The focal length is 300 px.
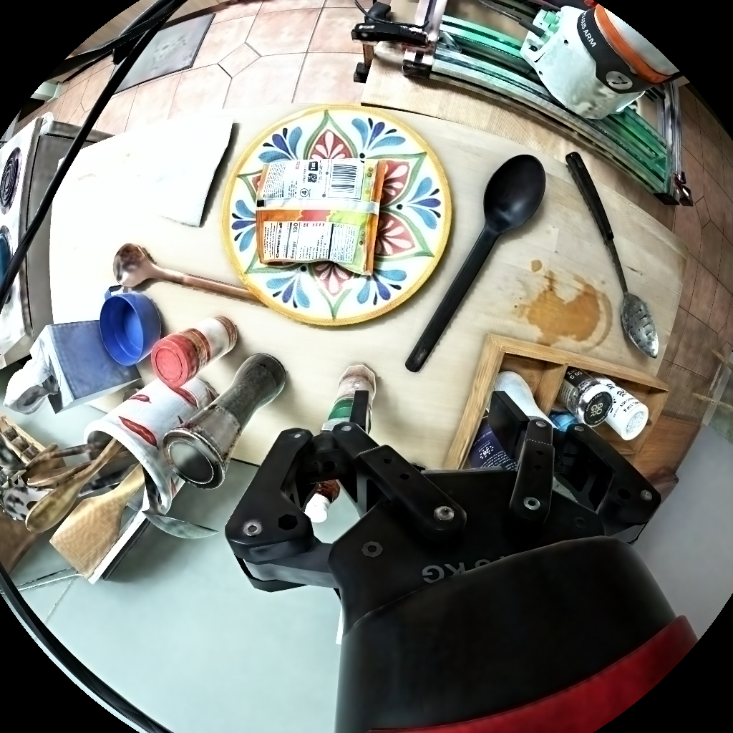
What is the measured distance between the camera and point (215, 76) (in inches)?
33.04

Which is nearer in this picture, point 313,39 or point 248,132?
point 248,132

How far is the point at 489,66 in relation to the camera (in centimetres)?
22.8

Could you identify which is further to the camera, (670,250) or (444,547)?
(670,250)

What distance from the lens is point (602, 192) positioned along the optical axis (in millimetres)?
262

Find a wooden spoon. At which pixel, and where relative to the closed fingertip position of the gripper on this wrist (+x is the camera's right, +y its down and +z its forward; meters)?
[64,496], offset (-0.386, 0.131, 0.022)

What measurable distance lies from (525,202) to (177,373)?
430mm

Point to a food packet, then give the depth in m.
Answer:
(318, 209), 0.278 m

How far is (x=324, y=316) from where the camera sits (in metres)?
0.34

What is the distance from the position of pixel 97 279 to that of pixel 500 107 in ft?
2.28

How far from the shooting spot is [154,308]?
0.35 metres

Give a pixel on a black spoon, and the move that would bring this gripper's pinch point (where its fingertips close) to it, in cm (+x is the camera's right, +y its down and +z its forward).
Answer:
[518, 174], offset (13.8, -24.0, 9.2)

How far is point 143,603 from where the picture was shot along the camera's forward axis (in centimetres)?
18.9

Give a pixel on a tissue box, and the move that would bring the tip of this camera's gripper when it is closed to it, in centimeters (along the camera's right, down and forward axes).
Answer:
(83, 376), offset (-44.4, -0.6, 12.2)

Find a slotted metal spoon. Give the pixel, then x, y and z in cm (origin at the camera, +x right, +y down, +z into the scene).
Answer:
(593, 200), at (28.6, -21.0, 25.6)

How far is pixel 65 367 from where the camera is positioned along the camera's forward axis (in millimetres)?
260

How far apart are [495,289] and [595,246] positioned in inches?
6.70

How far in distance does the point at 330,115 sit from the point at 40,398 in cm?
54.1

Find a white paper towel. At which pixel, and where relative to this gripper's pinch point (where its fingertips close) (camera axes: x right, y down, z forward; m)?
(195, 162), offset (-0.252, -0.278, 0.100)

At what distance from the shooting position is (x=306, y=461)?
0.358 feet

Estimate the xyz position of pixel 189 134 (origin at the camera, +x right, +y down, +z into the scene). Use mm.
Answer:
(-238, -311, 262)

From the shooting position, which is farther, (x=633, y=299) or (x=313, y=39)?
(x=313, y=39)

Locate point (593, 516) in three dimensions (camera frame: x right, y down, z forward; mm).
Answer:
(69, 46, 64)
